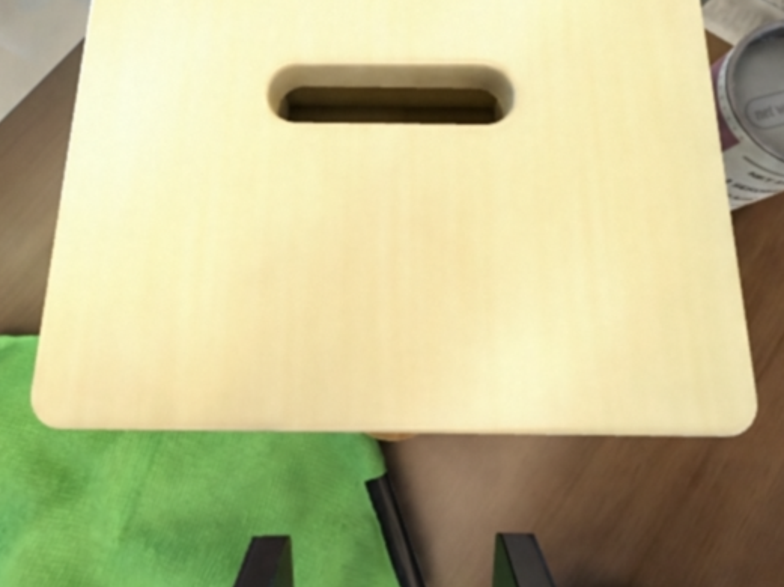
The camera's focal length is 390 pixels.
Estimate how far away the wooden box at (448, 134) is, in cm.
8.8
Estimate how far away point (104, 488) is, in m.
0.171
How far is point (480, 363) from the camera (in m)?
0.079
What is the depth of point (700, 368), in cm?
7.9
